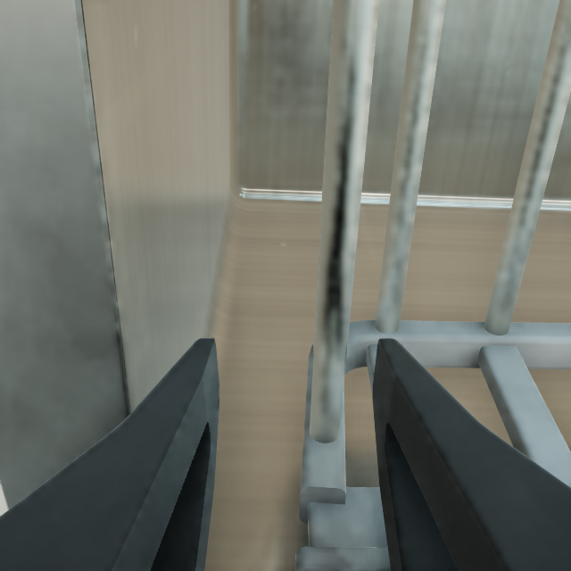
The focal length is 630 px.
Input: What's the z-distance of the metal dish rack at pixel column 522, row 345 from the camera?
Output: The estimated depth of the metal dish rack at pixel column 522, row 345 from the camera is 16.3 centimeters.
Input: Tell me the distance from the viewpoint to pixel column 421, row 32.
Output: Pixel column 421, row 32 sits 12.4 centimeters from the camera.
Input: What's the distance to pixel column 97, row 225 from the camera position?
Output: The camera sees pixel column 97, row 225 at a depth of 8.0 centimeters.
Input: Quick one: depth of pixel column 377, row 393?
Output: From where the picture was taken, pixel column 377, row 393 is about 11.0 centimeters away.
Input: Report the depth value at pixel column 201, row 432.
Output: Looking through the camera, pixel column 201, row 432 is about 9.3 centimeters away.
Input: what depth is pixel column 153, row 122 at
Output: Relative to the camera, pixel column 153, row 122 sits at a depth of 10.8 centimeters.
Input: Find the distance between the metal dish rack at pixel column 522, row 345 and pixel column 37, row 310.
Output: A string stretched from the metal dish rack at pixel column 522, row 345 to pixel column 37, row 310 would measure 12.3 centimeters.
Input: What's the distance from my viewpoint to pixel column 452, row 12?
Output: Looking through the camera, pixel column 452, row 12 is about 26.3 centimeters away.
